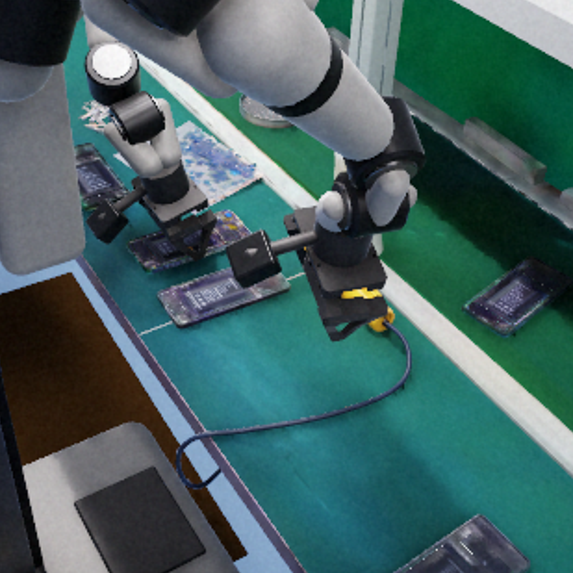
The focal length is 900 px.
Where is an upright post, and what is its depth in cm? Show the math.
Position in the image: (381, 28)
Edge pixels: (352, 24), (400, 28)
Size in the image = √((400 − 352)² + (28 − 24)²) = 48 px
Actual size ≈ 5.6 cm
Depth = focal length × actual size ÷ size in the image = 900 × 5.6 ÷ 48 = 105.0 cm
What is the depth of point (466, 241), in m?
1.275
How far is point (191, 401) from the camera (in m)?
1.018
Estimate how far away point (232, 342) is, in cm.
109.6
